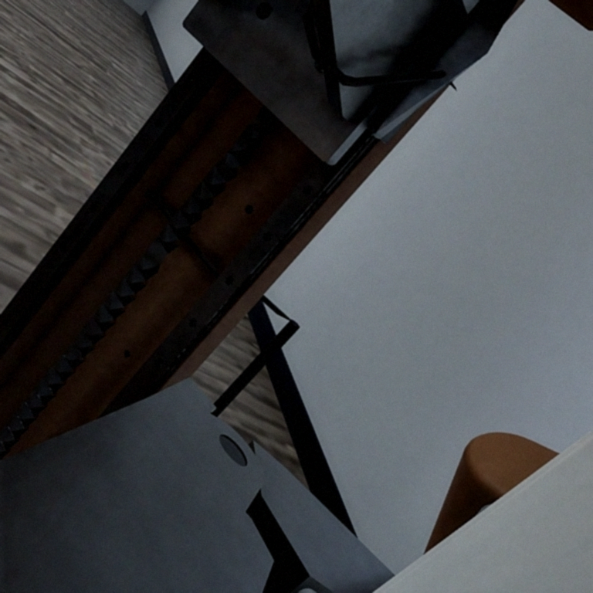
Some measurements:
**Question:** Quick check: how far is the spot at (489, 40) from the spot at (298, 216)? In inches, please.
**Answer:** 6.0 in

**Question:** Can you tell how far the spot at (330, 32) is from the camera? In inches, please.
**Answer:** 12.1 in

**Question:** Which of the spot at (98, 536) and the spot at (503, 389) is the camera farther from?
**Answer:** the spot at (503, 389)

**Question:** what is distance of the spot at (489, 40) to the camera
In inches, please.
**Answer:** 14.7 in

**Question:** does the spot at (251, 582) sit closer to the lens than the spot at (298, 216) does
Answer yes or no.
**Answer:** yes

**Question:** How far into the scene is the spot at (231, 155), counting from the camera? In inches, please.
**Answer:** 18.0 in

